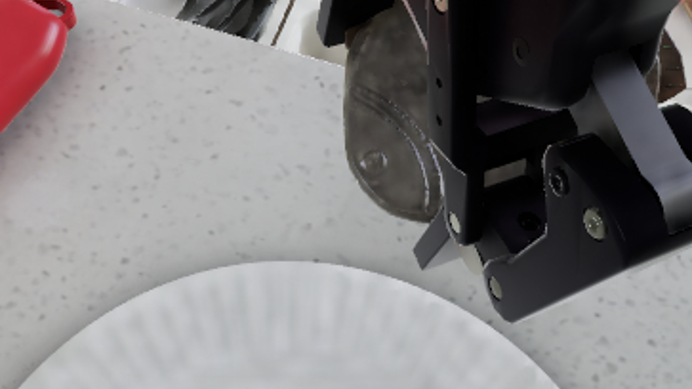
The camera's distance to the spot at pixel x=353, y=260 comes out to 29.6cm.
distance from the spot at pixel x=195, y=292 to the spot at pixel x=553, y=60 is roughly 18.3cm
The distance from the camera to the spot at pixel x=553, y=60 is 12.3cm.
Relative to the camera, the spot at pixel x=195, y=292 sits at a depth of 27.4cm.
